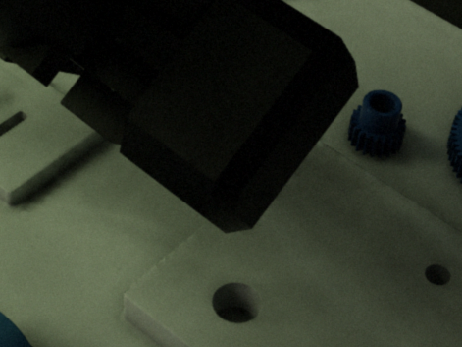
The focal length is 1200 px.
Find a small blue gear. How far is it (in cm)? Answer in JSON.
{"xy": [369, 127], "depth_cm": 47.4}
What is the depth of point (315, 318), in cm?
40.6
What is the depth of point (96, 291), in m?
0.425
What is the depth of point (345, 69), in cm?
32.7
